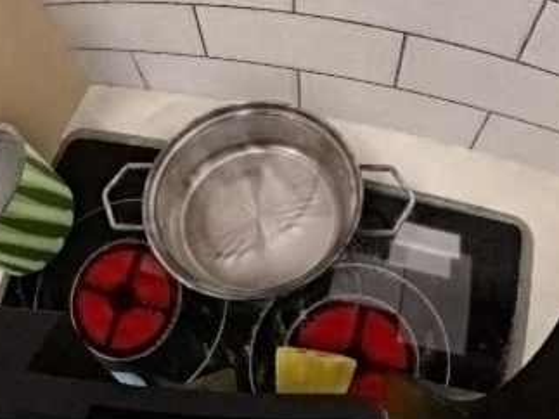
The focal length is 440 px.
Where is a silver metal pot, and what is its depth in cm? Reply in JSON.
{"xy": [272, 160], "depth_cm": 22.4}
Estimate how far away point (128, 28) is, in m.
0.20
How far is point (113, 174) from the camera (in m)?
0.23
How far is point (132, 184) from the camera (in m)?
0.22
